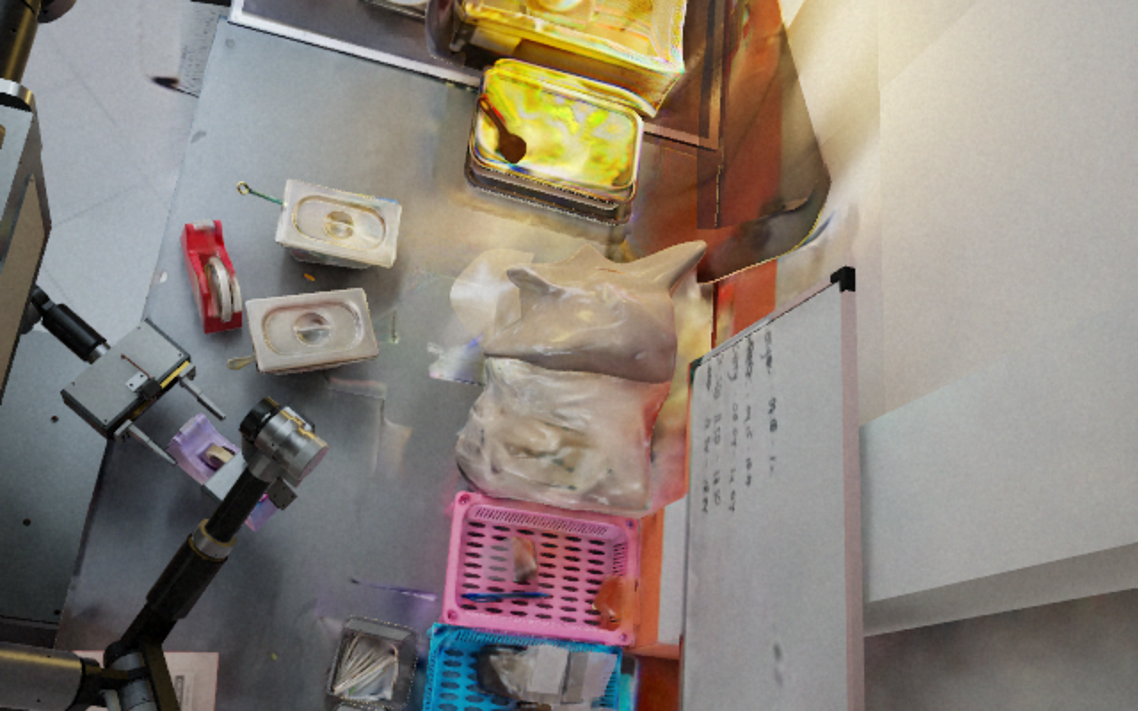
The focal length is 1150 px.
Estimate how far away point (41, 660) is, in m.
1.245
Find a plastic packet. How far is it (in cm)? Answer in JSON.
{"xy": [571, 694], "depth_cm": 171.0}
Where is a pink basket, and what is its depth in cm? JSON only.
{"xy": [607, 635], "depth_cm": 174.9}
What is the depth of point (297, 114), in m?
1.927
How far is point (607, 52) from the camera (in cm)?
201.6
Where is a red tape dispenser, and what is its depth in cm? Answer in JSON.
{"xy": [223, 310], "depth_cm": 169.8}
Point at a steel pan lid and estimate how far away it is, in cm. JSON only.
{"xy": [303, 326], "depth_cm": 170.9}
